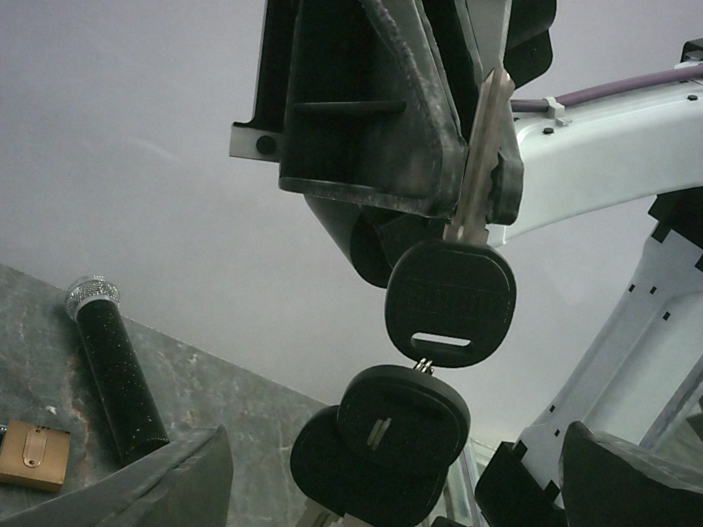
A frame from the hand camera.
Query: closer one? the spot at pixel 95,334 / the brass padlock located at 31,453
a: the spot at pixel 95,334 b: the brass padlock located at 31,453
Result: b
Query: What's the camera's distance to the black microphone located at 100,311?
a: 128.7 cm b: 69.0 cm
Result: b
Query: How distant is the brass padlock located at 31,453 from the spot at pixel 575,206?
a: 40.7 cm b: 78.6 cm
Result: a
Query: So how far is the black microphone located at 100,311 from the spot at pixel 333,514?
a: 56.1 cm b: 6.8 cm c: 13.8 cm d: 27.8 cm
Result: a
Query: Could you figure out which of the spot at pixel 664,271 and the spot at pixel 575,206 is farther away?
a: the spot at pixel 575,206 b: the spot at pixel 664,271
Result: b
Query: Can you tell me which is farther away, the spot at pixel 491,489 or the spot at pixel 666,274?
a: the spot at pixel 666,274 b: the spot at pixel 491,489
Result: b
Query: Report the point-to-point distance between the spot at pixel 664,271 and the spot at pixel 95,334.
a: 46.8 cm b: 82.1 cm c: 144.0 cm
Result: a
